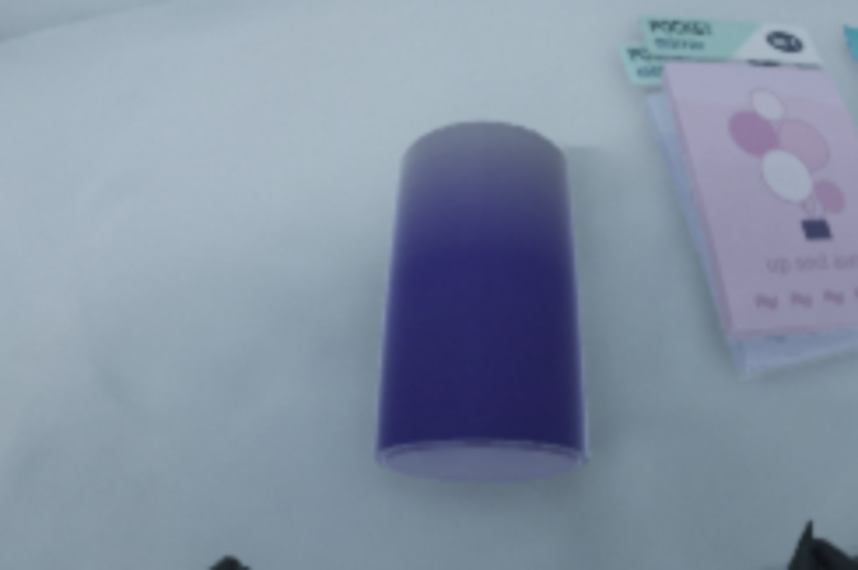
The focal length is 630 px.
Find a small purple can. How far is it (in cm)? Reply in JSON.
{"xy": [478, 257], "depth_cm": 14.6}
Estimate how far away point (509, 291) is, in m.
0.142
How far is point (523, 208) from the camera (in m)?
0.155
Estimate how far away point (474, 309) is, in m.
0.139
